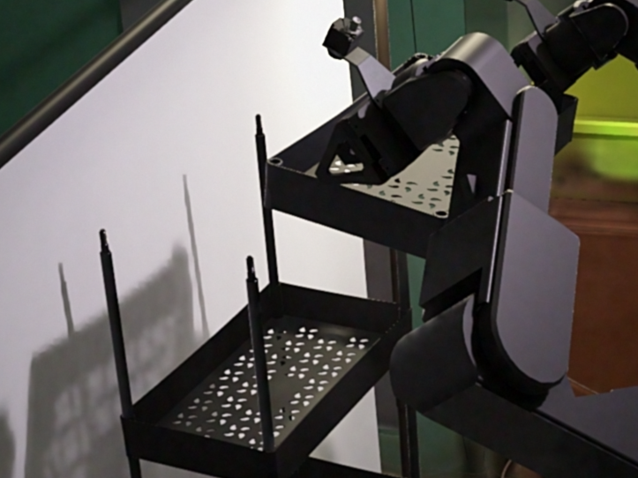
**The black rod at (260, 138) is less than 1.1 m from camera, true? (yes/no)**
No.

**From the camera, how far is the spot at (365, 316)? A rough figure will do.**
2.2 m.

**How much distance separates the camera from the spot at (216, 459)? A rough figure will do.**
2.0 m.

